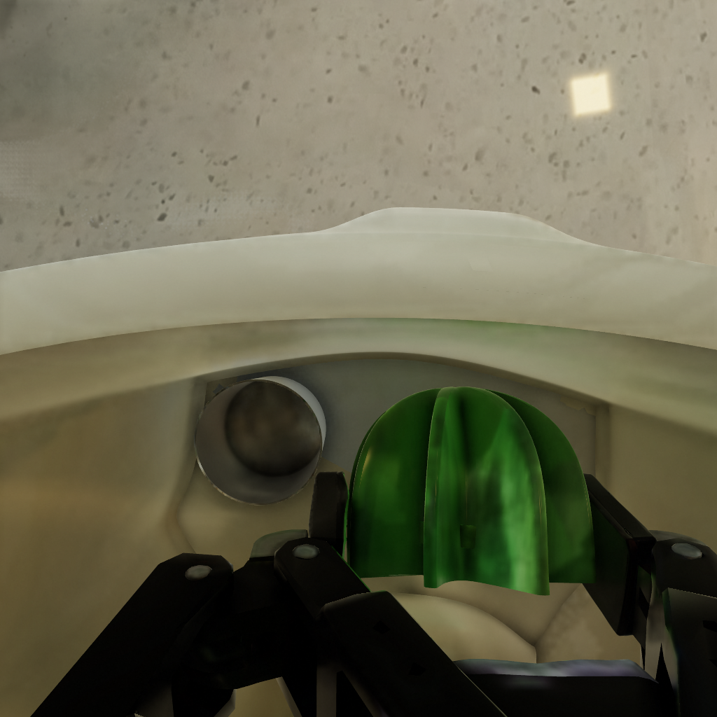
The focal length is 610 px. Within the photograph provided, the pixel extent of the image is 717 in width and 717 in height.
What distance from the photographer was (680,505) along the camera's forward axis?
223 mm

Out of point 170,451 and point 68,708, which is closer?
point 68,708

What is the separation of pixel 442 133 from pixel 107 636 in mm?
242

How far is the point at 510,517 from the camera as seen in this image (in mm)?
129

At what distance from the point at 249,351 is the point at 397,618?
0.094 metres

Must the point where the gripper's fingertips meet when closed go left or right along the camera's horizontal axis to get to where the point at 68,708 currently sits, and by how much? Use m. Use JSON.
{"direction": "left", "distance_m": 0.060}

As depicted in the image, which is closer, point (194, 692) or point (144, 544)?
point (194, 692)

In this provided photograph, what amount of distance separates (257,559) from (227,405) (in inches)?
6.34

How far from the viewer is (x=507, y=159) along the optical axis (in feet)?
0.892

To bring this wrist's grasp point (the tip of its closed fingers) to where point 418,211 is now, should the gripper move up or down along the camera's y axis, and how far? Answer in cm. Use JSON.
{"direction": "up", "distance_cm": 6.0}

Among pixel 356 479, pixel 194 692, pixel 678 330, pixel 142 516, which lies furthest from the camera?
pixel 142 516

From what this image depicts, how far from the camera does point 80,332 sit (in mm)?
73

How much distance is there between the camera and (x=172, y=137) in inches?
10.86

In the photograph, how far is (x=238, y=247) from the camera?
79 mm

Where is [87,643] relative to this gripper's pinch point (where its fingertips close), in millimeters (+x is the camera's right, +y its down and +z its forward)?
(-117, 60, 45)

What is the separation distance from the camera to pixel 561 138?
0.886ft

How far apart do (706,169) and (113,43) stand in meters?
0.269

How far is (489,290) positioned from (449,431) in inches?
2.70

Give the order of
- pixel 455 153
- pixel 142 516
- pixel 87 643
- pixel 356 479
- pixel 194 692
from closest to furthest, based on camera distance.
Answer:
pixel 194 692 → pixel 356 479 → pixel 87 643 → pixel 142 516 → pixel 455 153

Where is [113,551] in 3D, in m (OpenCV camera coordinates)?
(-0.092, 0.073, 0.230)

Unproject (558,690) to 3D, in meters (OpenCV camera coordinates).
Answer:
(0.028, 0.046, 0.085)

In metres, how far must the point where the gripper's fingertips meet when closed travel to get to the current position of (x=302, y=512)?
0.136

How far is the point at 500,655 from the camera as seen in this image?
0.251 m

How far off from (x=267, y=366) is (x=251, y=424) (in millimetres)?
28

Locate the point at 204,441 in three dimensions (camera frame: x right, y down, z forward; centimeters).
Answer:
(-6.5, 3.5, 25.7)

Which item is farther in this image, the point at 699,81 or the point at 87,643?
the point at 699,81

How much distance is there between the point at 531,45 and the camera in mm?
267
